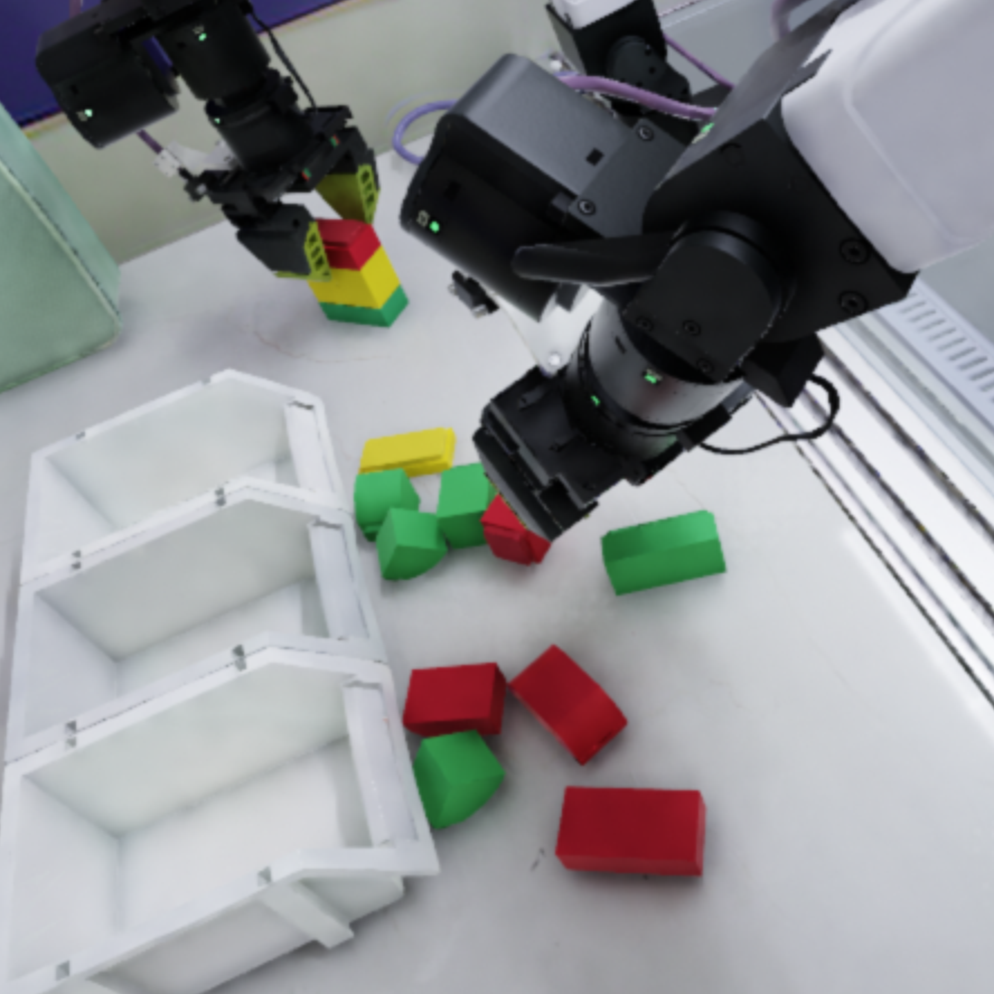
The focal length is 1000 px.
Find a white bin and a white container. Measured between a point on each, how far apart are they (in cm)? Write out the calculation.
White bin: pixel (162, 883), depth ≈ 51.3 cm
White container: pixel (153, 632), depth ≈ 61.6 cm
Difference in the image plane ≈ 12.1 cm
Depth difference = 61.6 − 51.3 = 10.3 cm
Distance = √(difference in the image plane² + depth difference²) = √(12.1² + 10.3²) = 15.9 cm
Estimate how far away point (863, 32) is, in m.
0.220
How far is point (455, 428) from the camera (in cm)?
69.5
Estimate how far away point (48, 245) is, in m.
0.804
